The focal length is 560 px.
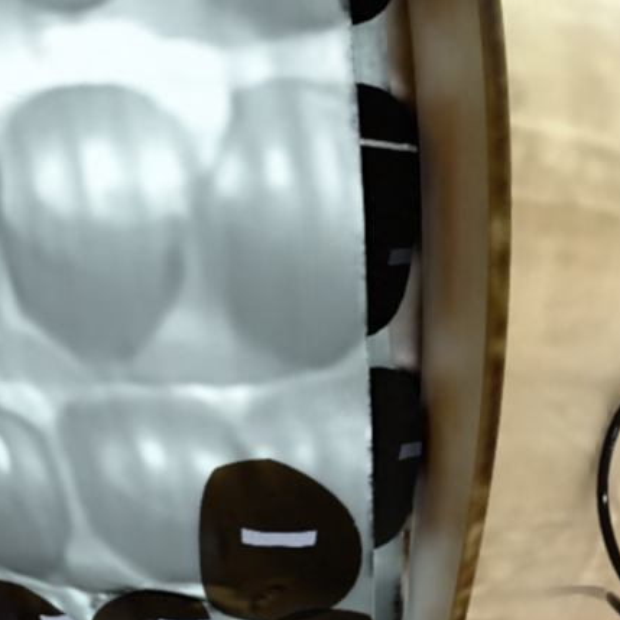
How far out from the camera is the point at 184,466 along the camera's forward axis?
134mm

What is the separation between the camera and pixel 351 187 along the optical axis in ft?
0.377

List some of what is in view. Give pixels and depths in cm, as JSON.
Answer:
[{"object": "brown lens", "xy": [299, 528], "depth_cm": 13.5}, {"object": "brown cardboard tray box", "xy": [464, 396], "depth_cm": 10.4}]

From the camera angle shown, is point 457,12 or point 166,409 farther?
point 166,409

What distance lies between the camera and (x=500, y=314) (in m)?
0.090

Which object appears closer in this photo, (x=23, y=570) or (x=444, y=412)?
(x=444, y=412)

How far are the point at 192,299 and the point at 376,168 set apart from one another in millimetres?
49

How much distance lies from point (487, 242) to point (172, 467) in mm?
93

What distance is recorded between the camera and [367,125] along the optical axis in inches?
4.68

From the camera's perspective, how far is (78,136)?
4.34 inches

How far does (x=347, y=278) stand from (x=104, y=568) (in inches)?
4.29

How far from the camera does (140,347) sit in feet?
0.409

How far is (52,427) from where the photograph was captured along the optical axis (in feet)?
0.428

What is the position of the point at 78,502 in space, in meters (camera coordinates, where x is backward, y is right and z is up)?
(-0.137, -0.063, -0.051)

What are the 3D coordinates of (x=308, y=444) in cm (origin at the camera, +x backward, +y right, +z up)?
(-13.2, 0.0, -3.2)

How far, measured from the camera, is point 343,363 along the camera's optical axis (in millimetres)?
126

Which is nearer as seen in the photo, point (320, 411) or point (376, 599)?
point (320, 411)

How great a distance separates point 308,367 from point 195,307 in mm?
29
